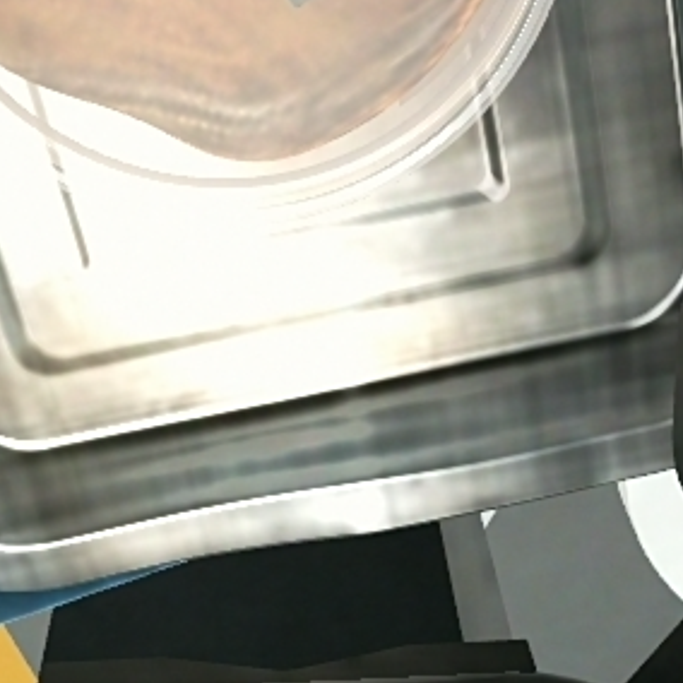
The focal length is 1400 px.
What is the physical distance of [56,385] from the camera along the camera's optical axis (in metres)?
0.261

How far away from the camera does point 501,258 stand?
0.830 feet

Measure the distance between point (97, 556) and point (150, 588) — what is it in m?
0.232

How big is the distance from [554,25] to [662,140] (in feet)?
0.097

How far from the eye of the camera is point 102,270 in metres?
0.250

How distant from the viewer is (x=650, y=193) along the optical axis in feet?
0.818

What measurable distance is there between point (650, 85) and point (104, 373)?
11.2 centimetres

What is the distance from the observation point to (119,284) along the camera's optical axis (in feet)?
0.824

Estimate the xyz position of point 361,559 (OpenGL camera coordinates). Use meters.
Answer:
(0.007, -0.070, -0.459)

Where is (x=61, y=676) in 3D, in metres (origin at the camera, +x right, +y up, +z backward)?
(-0.018, -0.021, -0.089)

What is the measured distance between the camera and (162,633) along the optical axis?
18.18 inches

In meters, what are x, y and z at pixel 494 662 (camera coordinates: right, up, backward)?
(0.010, -0.020, -0.090)

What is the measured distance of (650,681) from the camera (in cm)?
7.6

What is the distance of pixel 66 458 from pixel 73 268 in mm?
39

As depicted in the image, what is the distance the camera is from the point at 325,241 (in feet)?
0.818

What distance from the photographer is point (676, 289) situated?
259mm

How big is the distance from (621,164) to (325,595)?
0.780ft

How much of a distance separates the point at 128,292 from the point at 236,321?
0.020m
